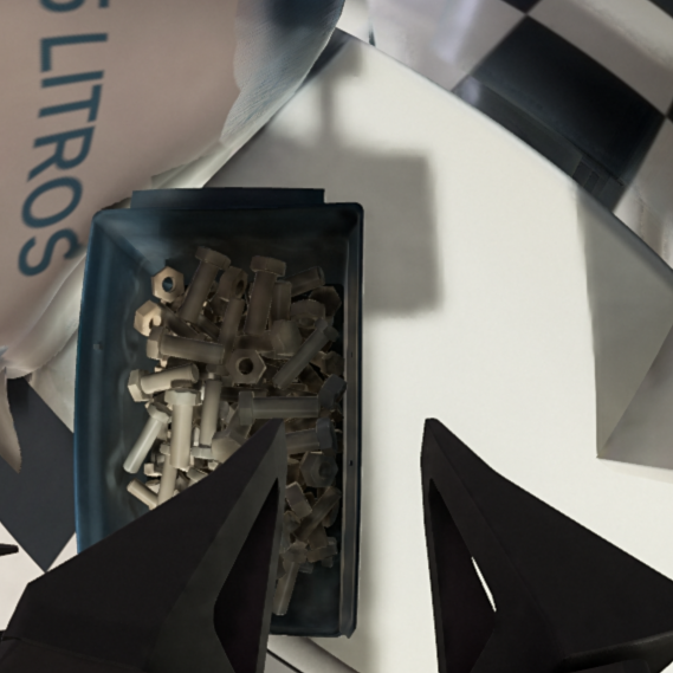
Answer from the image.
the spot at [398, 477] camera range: 0.225 metres.
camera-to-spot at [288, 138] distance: 0.252 metres.
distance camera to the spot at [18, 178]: 0.135 metres.
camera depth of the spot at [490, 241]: 0.241 metres.
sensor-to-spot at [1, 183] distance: 0.130 metres.
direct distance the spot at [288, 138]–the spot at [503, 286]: 0.140 metres.
